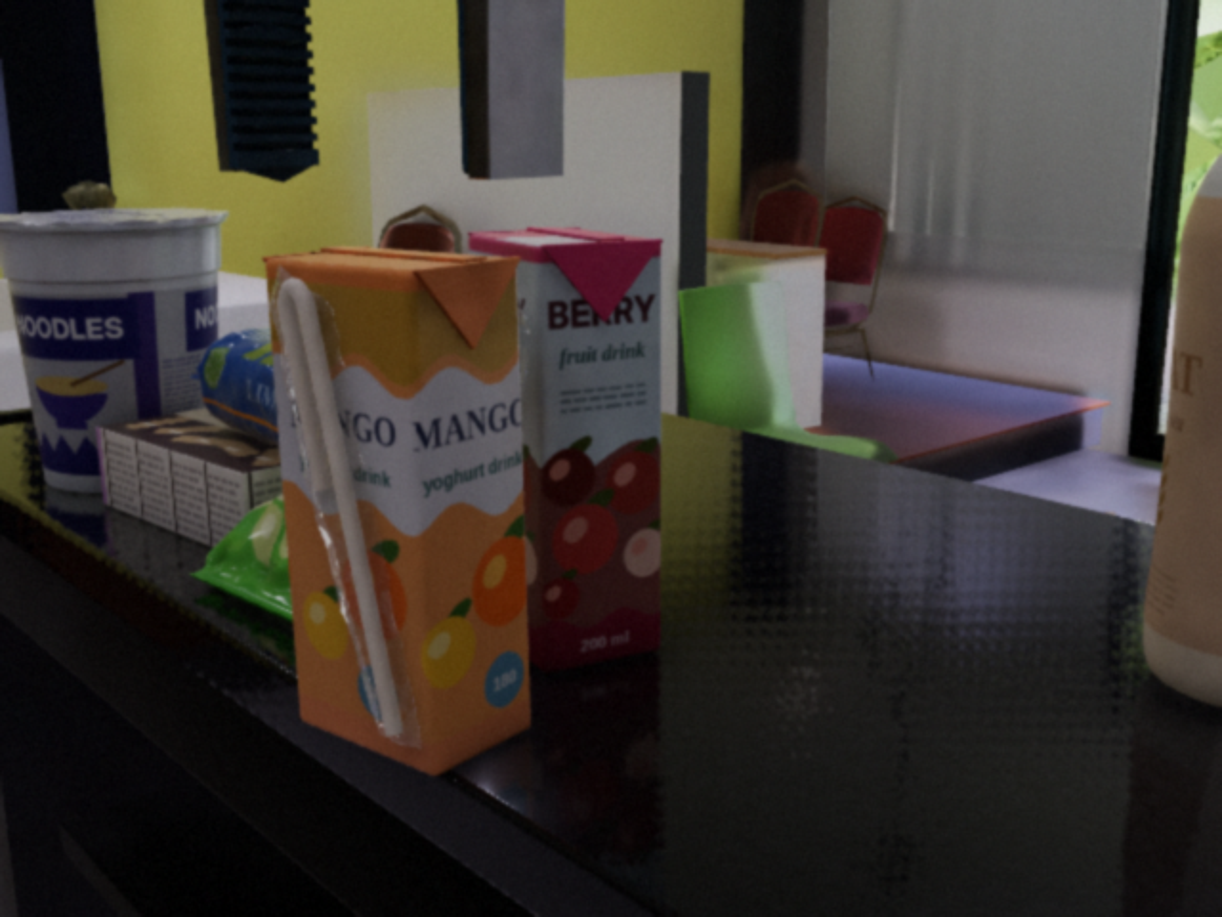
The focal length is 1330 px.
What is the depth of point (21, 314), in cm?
54.4
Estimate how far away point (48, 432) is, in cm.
55.6
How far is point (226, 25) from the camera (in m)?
0.314
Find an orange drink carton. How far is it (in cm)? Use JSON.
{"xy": [354, 346], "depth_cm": 29.7}
